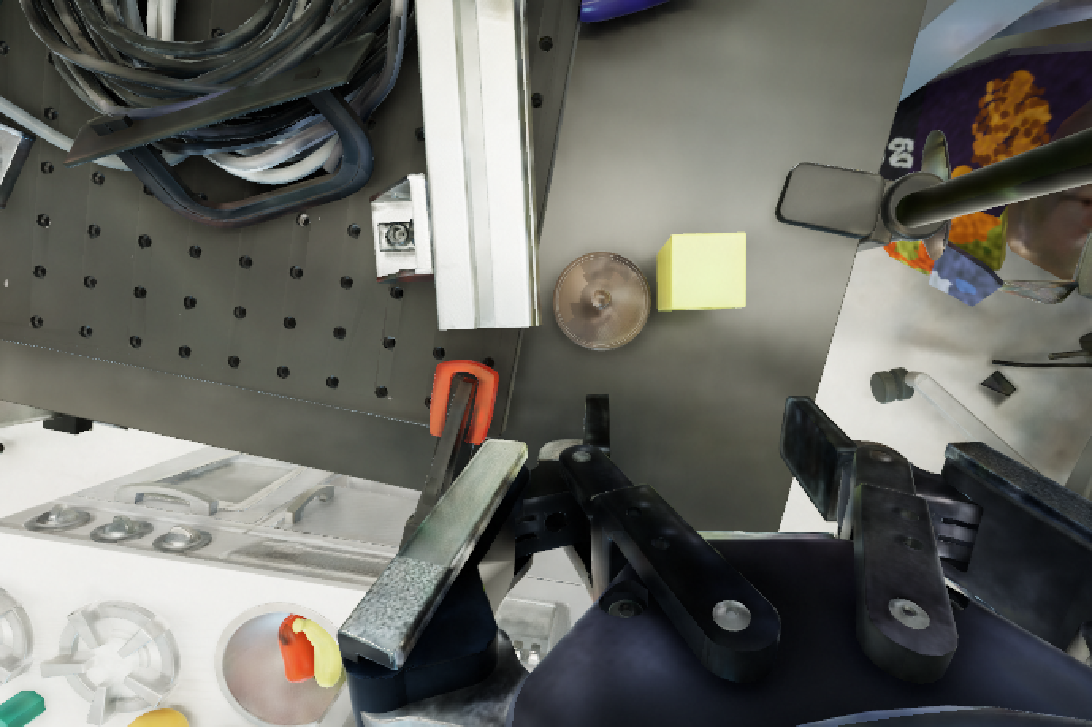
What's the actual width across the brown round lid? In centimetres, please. 4.9 cm
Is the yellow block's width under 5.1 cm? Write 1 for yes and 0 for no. 1
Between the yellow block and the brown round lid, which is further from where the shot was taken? The brown round lid
